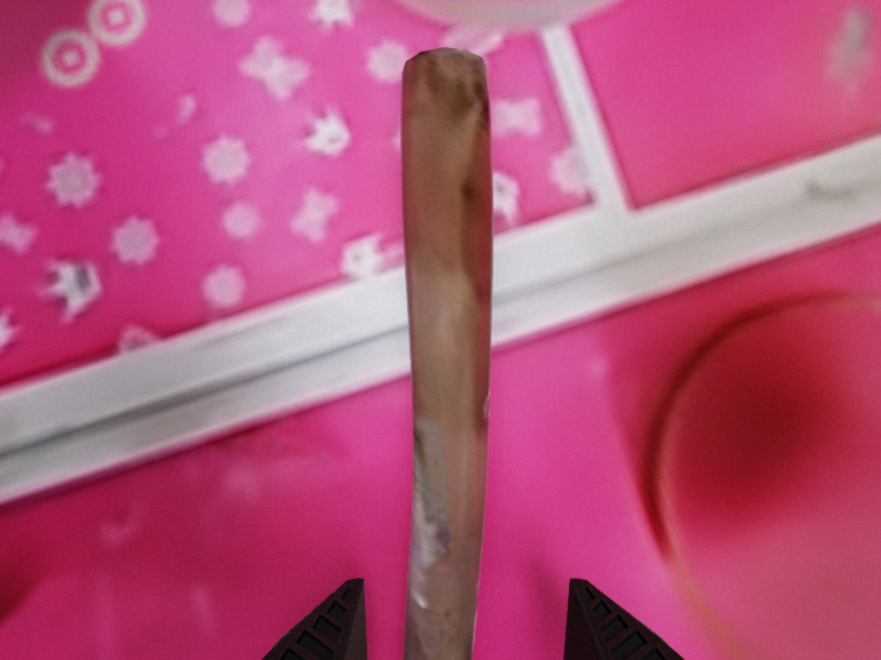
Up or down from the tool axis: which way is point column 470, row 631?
down

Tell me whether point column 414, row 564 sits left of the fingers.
yes

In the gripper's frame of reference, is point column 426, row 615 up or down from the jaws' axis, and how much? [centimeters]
down 1.1 cm

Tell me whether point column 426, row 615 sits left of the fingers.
yes

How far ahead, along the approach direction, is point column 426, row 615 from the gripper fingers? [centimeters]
0.8 cm

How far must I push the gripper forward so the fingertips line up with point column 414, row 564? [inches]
0.6 in

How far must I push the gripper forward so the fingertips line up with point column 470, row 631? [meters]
0.009 m

